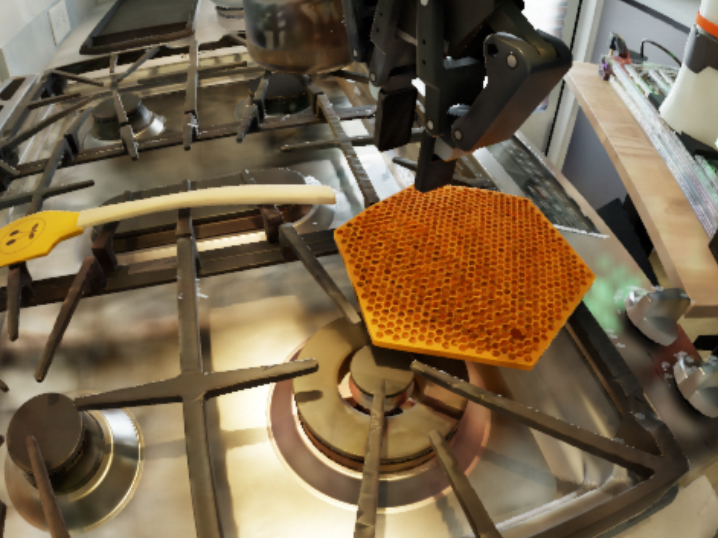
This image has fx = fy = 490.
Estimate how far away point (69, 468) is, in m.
0.25
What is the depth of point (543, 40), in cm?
16.2
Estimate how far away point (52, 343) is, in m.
0.28
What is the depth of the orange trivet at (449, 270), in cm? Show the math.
Physical span ≈ 17.4 cm
Edge pixels: (340, 253), (586, 293)
Span in the image = √((586 - 340)² + (293 - 253)²) = 249 px
Distance from the camera = focal length · physical span / span in the image = 490 · 17.4 / 249 = 34.2 cm
